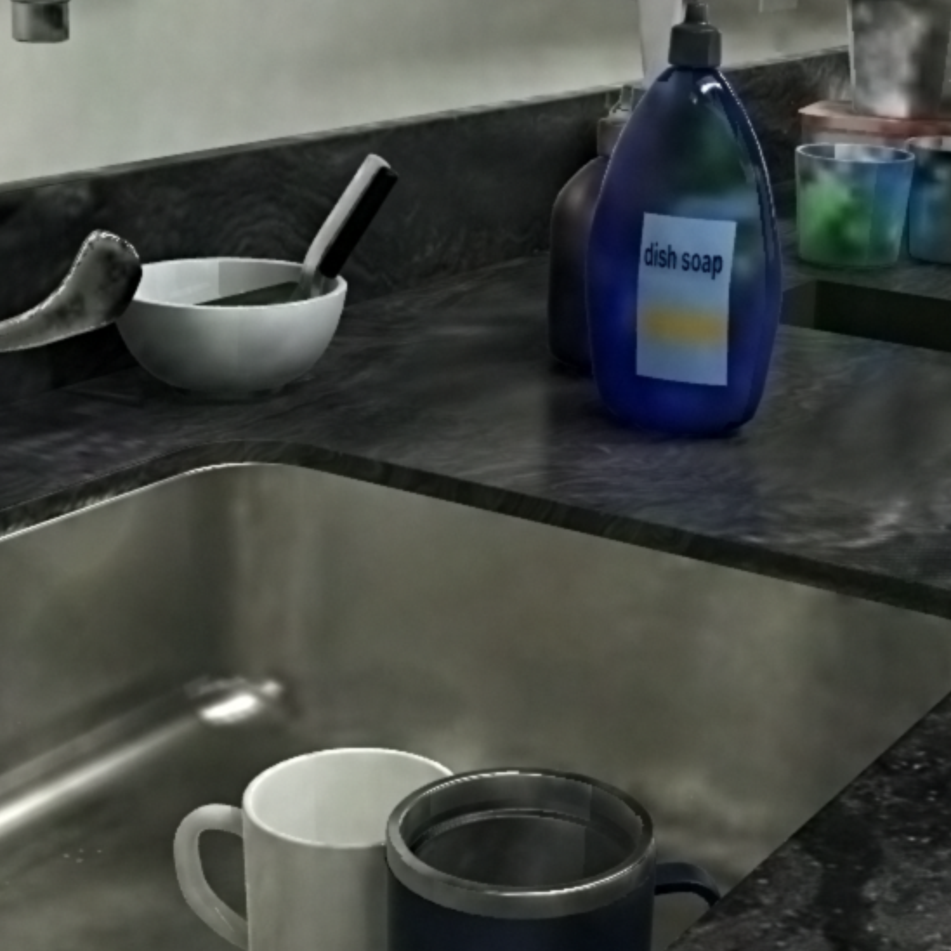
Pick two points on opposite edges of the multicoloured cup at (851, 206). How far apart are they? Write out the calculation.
Physical size ≈ 7.5 cm
Endpoints: (796, 206), (905, 206)
Size in pixels = 905 − 796 = 109 px
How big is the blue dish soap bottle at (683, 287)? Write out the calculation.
Physical size ≈ 19.8 cm
Endpoints: (683, 21), (683, 433)
Size in pixels = 433 − 21 = 412 px
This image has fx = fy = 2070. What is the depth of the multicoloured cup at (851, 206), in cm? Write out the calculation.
Depth = focal length × physical size ÷ size in pixels = 2070 × 7.5 ÷ 109 = 142.4 cm
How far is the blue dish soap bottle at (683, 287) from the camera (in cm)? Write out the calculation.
Depth = focal length × physical size ÷ size in pixels = 2070 × 19.8 ÷ 412 = 99.5 cm
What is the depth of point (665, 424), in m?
1.013
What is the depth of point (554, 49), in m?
1.447
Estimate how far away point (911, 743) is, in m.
0.678
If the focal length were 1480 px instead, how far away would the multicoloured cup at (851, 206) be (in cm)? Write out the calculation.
Depth = focal length × physical size ÷ size in pixels = 1480 × 7.5 ÷ 109 = 101.8 cm
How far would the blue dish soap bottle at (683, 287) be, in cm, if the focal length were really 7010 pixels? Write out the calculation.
Depth = focal length × physical size ÷ size in pixels = 7010 × 19.8 ÷ 412 = 336.9 cm
